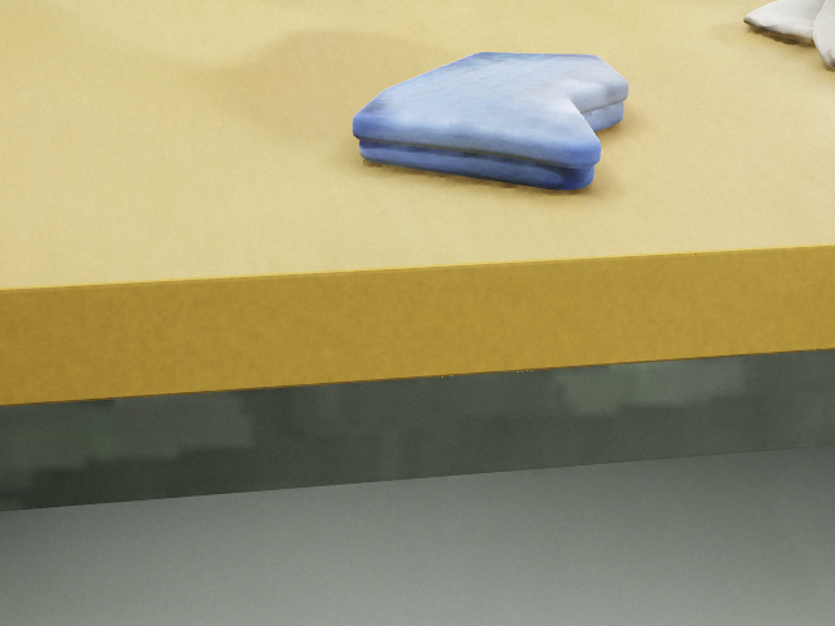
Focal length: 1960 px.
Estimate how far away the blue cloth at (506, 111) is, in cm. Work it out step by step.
Real size ≈ 7.7 cm
Opposite edges: (379, 93), (607, 127)
Size in pixels = √((607 - 379)² + (127 - 93)²) = 231 px
Depth = focal length · real size / size in pixels = 1960 · 7.7 / 231 = 65.3 cm
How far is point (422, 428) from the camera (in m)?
0.556
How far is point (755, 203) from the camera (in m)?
0.582
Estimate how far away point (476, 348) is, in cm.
52.7
